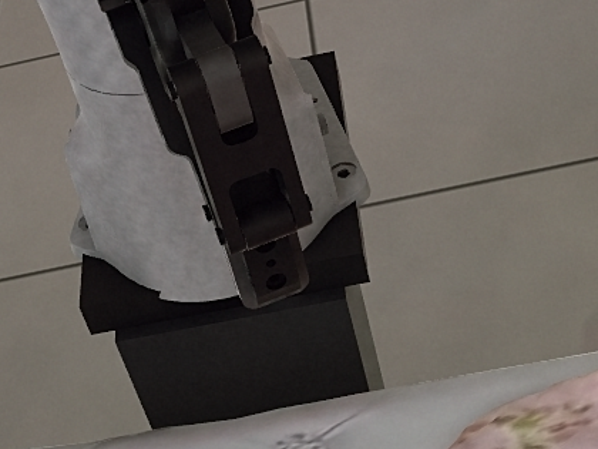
Check if pixel (84, 121) is closer to camera than pixel (202, 116). Reply YES or NO.

NO

distance camera pixel (563, 434)
In cm, please.

66.1 centimeters

depth from camera for pixel (328, 301)
In cm, please.

83.7 centimeters

